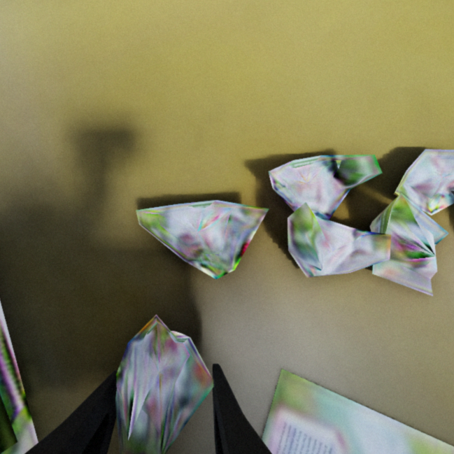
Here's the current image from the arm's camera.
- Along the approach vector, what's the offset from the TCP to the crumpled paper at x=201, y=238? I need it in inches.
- approx. 1.3 inches
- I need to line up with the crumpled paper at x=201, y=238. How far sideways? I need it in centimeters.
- right 1.7 centimeters
